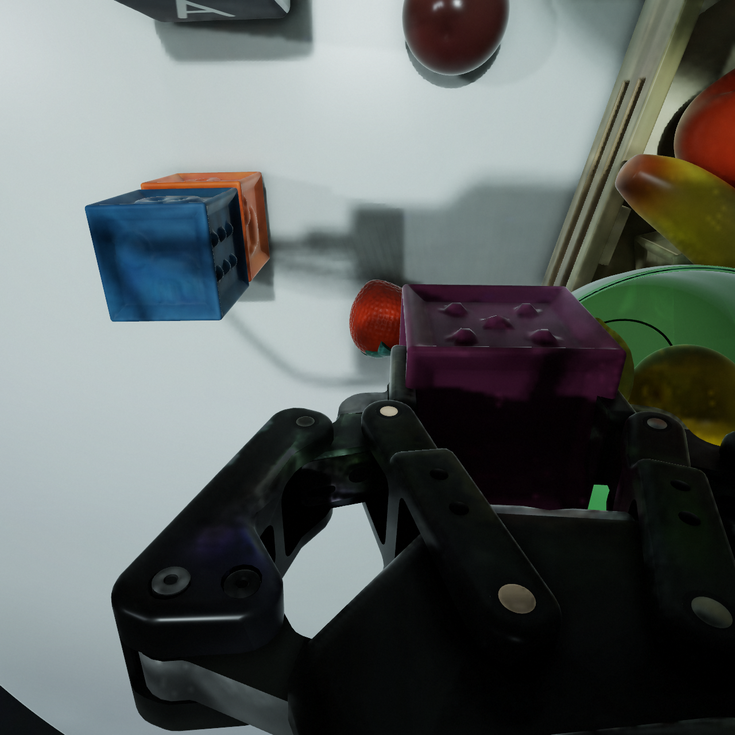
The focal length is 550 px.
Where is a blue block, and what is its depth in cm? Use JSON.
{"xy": [195, 232], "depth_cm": 24.5}
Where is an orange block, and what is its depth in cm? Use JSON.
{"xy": [247, 200], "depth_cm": 31.2}
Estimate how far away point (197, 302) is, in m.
0.26
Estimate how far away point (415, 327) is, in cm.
14.6
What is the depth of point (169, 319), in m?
0.26
